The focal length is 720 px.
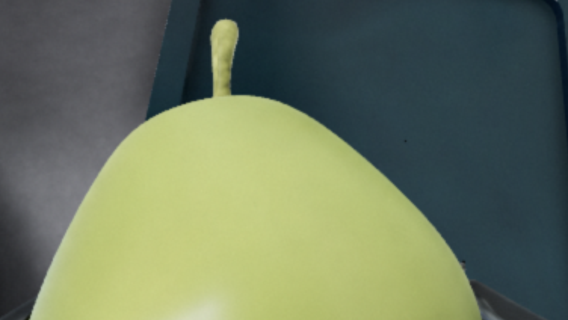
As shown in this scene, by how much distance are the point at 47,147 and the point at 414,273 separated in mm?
179

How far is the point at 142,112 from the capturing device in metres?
0.257

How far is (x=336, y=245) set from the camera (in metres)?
0.097

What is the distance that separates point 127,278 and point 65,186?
0.156m

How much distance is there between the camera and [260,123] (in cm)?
11.3

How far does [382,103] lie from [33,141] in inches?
4.87

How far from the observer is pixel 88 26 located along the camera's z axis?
0.885 ft

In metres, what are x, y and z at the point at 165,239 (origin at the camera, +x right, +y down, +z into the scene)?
(-0.016, 0.011, 0.098)

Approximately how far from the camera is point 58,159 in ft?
0.810

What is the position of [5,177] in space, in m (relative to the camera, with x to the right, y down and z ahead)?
(-0.094, 0.006, 0.243)

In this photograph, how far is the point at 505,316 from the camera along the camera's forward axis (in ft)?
0.374

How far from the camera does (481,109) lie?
264mm

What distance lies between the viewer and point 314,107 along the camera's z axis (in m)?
0.258

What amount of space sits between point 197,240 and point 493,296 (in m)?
0.054

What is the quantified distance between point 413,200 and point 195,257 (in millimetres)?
161

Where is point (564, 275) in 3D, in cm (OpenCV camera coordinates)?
(9.2, 3.8, 24.0)

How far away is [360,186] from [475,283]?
0.115 feet

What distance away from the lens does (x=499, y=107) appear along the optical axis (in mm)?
264
